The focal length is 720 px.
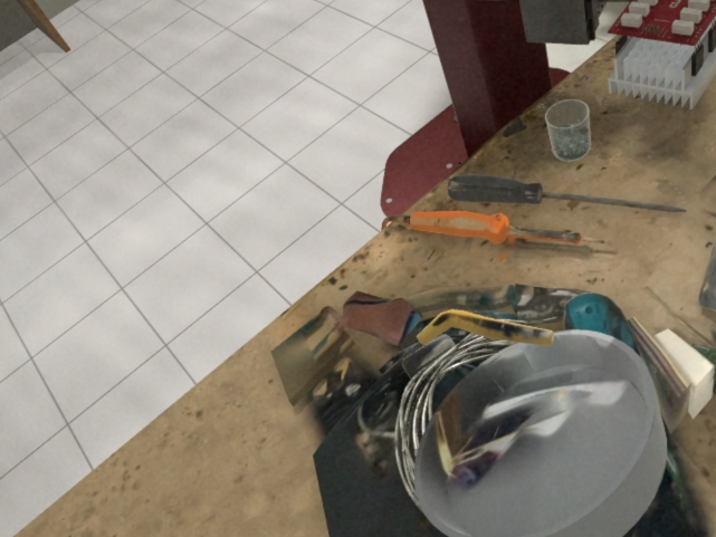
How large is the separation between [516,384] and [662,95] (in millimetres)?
439

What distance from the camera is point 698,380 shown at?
528 millimetres

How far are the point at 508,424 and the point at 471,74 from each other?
2.609 feet

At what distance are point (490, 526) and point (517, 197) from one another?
0.389 metres

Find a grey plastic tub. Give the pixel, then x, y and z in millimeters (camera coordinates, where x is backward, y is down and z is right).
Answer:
(517, 488), at (-482, 151, 110)

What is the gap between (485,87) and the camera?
3.890 feet

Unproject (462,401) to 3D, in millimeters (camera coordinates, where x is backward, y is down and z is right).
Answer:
(-563, 106, 84)

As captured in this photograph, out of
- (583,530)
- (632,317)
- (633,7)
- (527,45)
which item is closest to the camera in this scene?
(583,530)

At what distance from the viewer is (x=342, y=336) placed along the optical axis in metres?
0.728

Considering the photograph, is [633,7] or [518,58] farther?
[518,58]

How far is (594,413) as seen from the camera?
1.607 feet

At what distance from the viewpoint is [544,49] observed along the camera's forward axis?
1202mm

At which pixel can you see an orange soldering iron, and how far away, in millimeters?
[499, 223], 730 millimeters

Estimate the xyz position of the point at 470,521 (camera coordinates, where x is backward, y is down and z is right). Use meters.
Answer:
(-0.485, 0.175, 0.078)

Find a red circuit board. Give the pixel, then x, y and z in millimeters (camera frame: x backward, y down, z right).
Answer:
(655,15), at (-775, -277, 326)

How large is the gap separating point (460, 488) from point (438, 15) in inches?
33.75

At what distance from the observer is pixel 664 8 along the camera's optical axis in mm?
777

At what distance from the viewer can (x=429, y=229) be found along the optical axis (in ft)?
2.552

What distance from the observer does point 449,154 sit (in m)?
1.484

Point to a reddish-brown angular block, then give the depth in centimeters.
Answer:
[371, 316], 71.1 centimeters

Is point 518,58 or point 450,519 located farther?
point 518,58
